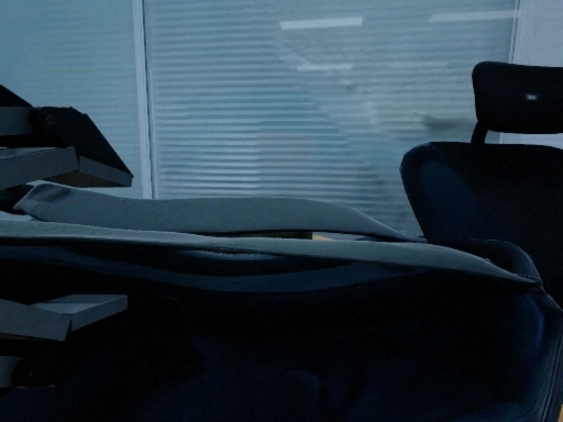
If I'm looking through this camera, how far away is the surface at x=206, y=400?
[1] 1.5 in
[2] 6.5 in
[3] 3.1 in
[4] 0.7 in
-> 2
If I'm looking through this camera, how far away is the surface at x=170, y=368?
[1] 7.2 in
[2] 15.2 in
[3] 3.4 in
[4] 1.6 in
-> 1
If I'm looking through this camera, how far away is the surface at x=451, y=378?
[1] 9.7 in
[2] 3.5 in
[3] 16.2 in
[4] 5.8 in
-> 4
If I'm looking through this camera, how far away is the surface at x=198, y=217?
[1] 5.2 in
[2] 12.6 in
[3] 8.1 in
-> 2
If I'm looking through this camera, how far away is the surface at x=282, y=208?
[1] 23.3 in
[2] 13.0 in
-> 2
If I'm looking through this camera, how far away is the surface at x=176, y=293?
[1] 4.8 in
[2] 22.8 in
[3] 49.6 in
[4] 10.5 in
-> 4
